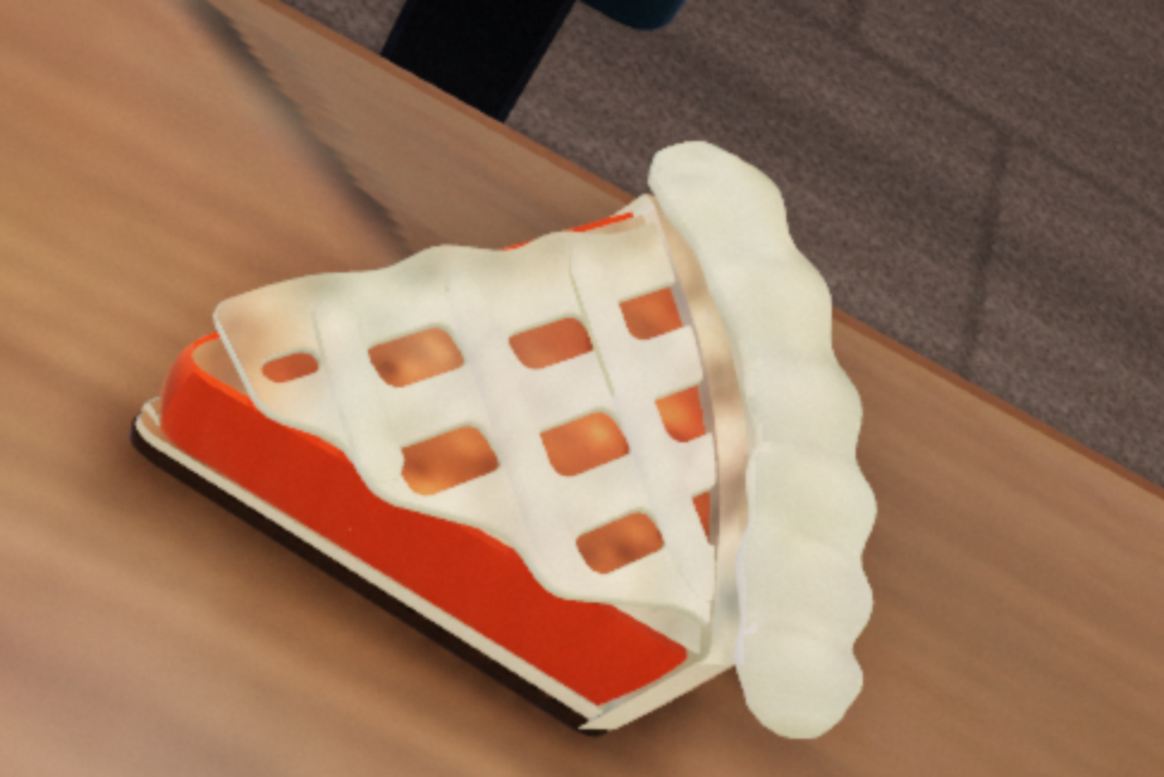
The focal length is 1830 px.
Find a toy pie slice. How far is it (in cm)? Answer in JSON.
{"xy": [608, 534], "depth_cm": 17.2}
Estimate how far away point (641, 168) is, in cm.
137.8
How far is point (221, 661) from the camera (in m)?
0.17
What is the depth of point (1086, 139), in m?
1.65
